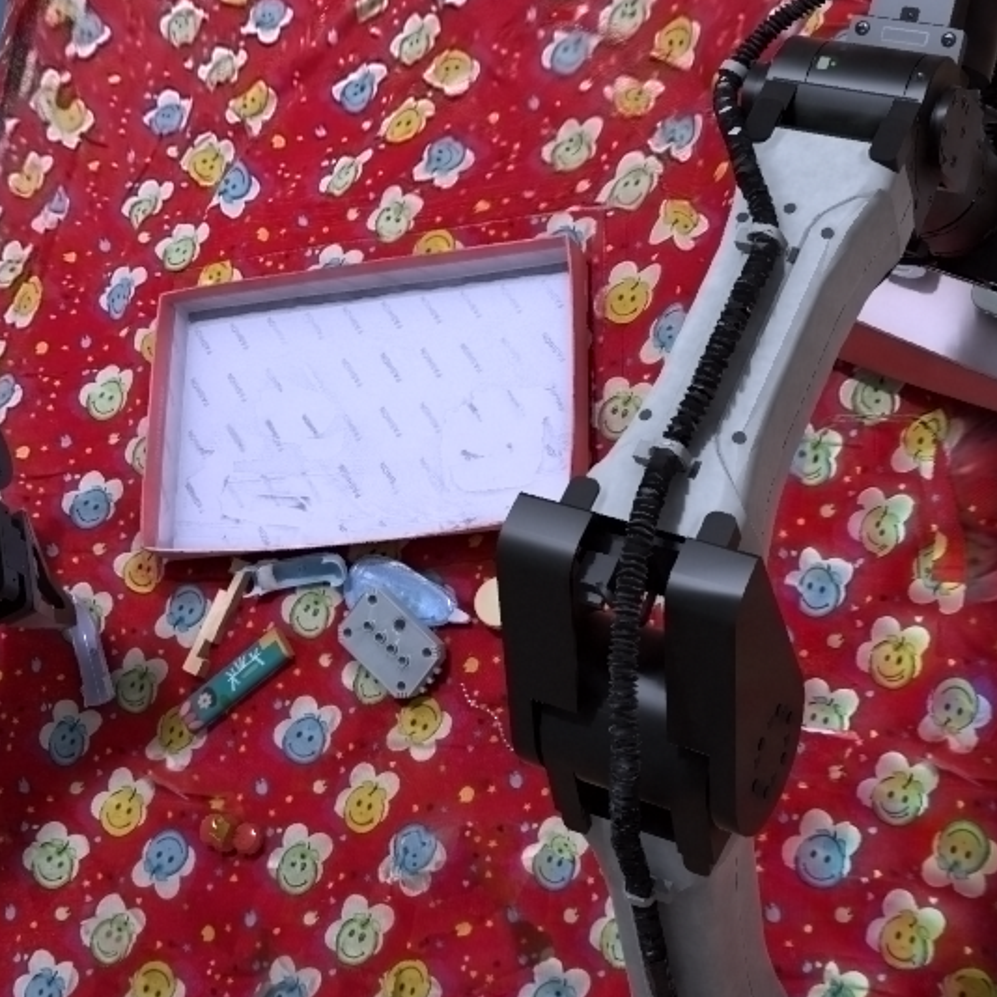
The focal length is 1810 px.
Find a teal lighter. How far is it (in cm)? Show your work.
Pixel: (258, 665)
Opposite edges: (183, 724), (287, 639)
Apparent span = √((287 - 183)² + (724 - 639)²) = 134 px
Real span ≈ 8.2 cm
Distance from the camera = focal length · real span / apparent span = 1810 · 8.2 / 134 = 110.8 cm
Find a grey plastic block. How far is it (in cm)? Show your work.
Pixel: (387, 658)
Opposite edges: (352, 603), (432, 683)
Apparent span = √((432 - 352)² + (683 - 603)²) = 113 px
Real span ≈ 6.9 cm
Distance from the camera = focal length · real span / apparent span = 1810 · 6.9 / 113 = 110.5 cm
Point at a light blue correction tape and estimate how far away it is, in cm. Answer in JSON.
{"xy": [421, 596], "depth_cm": 108.6}
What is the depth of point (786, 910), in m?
0.969
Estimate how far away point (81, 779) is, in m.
1.128
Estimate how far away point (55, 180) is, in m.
1.320
